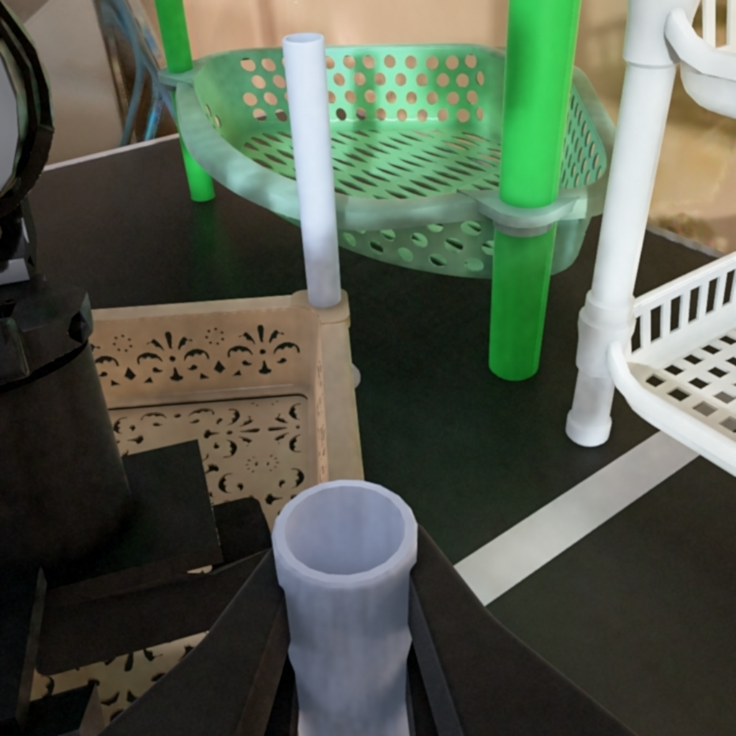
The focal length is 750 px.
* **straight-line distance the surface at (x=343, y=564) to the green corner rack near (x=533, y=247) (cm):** 30
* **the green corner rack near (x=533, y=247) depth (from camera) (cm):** 38
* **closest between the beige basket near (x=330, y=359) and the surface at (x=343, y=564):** surface at (x=343, y=564)
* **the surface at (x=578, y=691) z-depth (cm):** 7
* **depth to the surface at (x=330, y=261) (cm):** 39
